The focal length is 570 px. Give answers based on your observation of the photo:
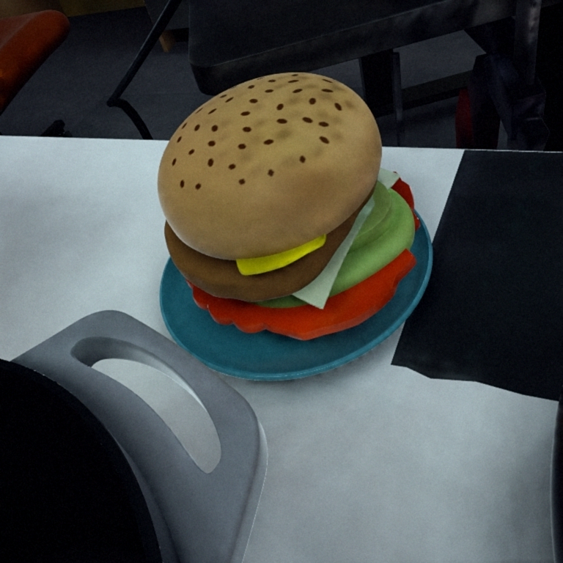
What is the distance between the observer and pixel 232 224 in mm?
142

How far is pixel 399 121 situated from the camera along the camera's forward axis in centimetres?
39.1

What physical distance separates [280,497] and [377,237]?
0.077 meters

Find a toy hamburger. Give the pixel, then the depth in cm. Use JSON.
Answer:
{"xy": [245, 220], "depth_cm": 14.0}

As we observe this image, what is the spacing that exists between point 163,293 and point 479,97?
308 millimetres

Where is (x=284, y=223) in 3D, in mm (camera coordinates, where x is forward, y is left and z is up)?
(140, -1, 14)

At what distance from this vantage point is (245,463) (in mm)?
76

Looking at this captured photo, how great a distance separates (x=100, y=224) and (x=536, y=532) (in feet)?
0.667

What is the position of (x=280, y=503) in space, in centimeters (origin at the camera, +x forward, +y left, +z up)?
(15.0, 0.0, -5.8)

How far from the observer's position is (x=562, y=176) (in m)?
0.207

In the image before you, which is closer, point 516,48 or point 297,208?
point 297,208

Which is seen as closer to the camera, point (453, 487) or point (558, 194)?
point (453, 487)

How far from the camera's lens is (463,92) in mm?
434

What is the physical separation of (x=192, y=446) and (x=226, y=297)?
0.150 feet

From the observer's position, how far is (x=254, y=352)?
0.182 meters

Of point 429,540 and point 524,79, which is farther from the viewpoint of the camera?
point 524,79

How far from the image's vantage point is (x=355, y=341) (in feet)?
0.572

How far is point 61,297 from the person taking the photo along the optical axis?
0.227 metres
